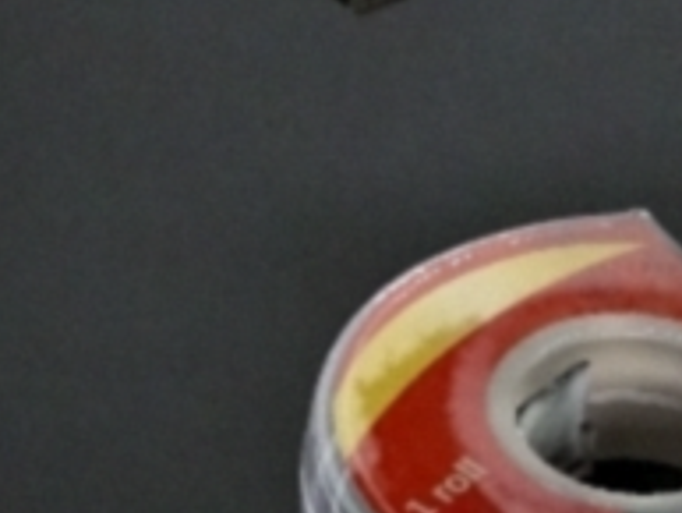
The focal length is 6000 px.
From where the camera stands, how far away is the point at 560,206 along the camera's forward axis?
658 millimetres

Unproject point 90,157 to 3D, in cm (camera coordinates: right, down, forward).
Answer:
(-2.8, -1.1, 66.3)

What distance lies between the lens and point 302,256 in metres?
0.651

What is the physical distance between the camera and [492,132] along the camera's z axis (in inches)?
26.29

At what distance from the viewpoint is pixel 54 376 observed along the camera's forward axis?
2.084 feet

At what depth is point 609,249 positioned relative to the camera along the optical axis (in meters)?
0.624

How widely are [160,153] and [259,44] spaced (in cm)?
2.3

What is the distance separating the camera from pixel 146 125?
667 millimetres

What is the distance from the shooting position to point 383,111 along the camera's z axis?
2.199ft

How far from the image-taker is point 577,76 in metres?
0.676

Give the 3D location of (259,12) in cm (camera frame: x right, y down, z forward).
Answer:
(-0.9, -2.8, 68.3)

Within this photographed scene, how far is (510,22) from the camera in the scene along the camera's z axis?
0.683 metres

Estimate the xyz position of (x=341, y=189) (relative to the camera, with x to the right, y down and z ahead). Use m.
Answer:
(0.000, -0.007, 0.660)
